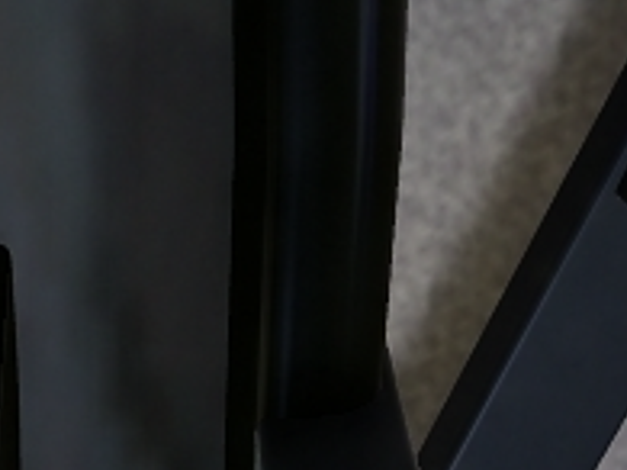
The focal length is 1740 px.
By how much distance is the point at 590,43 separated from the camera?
770 millimetres

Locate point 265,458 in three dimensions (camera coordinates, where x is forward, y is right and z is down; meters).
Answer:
(0.080, -0.002, 0.010)

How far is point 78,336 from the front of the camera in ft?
0.400

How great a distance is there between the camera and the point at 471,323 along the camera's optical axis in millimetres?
819

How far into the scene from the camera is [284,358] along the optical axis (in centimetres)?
8.1

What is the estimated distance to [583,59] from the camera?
0.773 m

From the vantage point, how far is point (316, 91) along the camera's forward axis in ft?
0.245

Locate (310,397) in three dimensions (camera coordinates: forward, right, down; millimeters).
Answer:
(82, 0, 8)

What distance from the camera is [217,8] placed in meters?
0.078

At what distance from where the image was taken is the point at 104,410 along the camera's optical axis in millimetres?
115

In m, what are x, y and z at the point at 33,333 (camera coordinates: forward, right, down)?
(0.140, -0.023, 0.008)

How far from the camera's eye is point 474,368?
2.467 ft
